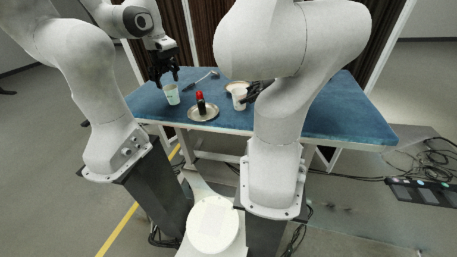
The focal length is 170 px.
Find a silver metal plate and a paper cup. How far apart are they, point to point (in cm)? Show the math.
Silver metal plate: at (194, 116), depth: about 73.5 cm
Paper cup: at (169, 92), depth: about 77.7 cm
Difference across the image: about 16.7 cm
Depth difference = 77.7 - 73.5 = 4.2 cm
Straight-line distance = sqrt(difference across the image^2 + depth difference^2) = sqrt(16.7^2 + 4.2^2) = 17.2 cm
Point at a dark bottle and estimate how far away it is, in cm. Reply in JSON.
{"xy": [202, 109], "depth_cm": 70.8}
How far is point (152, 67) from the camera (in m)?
0.68
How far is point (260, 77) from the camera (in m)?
0.28
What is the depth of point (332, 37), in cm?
24.5
